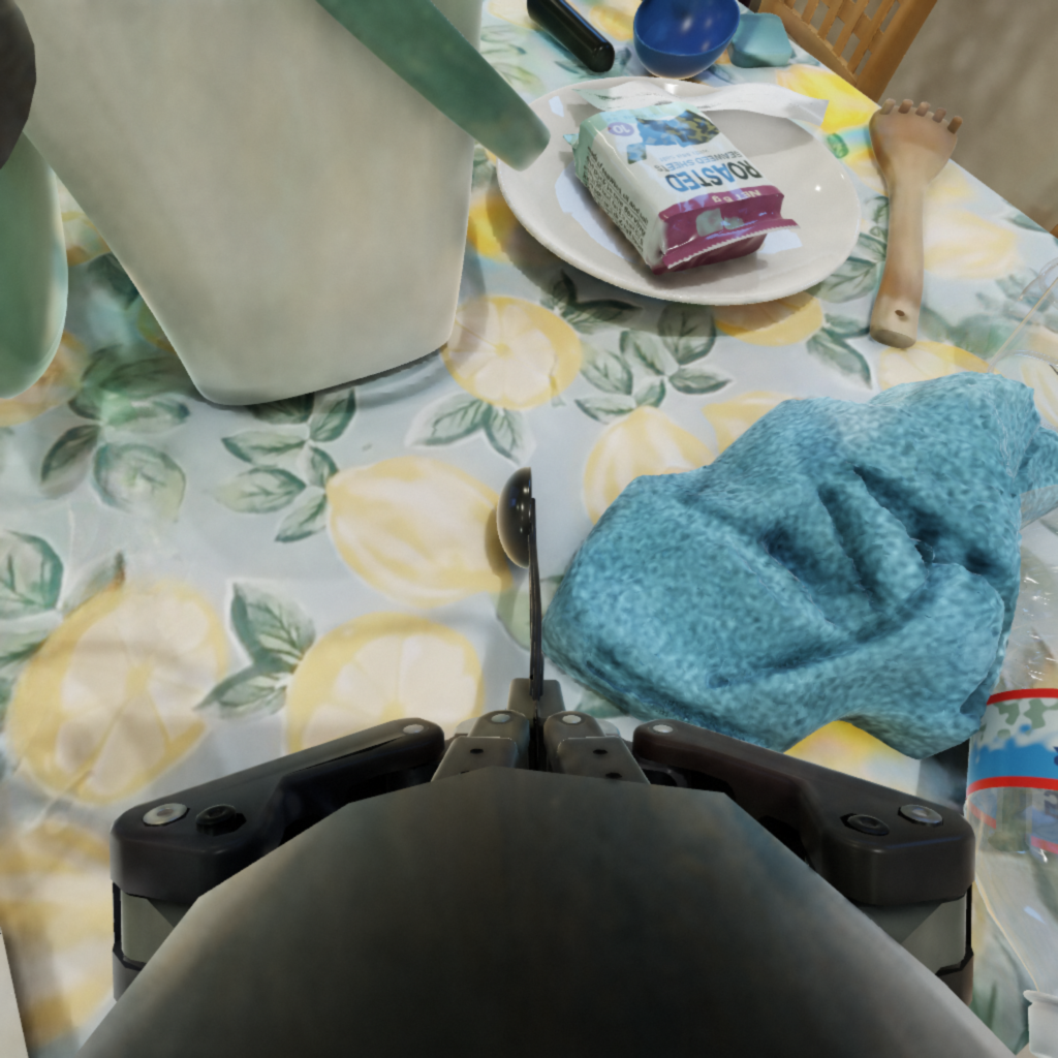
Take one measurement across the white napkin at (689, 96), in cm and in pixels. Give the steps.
Physical size ≈ 17.6 cm
Endpoints: (573, 88), (827, 107)
Size in the image = √((827 - 573)² + (107 - 88)²) = 255 px
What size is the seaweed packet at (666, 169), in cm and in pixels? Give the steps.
Physical size ≈ 11.3 cm
Endpoints: (618, 109), (737, 258)
Size in the image = √((737 - 618)² + (258 - 109)²) = 191 px
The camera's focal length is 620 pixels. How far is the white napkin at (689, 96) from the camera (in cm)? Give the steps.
Depth = focal length · physical size / size in the image = 620 · 17.6 / 255 = 42.8 cm
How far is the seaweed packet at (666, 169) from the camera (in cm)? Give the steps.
Depth = focal length · physical size / size in the image = 620 · 11.3 / 191 = 36.7 cm
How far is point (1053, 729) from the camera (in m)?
0.199
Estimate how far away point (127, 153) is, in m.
0.187
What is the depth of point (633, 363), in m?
0.333
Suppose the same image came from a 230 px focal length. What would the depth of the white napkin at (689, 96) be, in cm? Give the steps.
Depth = focal length · physical size / size in the image = 230 · 17.6 / 255 = 15.9 cm
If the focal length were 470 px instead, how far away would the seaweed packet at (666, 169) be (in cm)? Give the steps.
Depth = focal length · physical size / size in the image = 470 · 11.3 / 191 = 27.8 cm
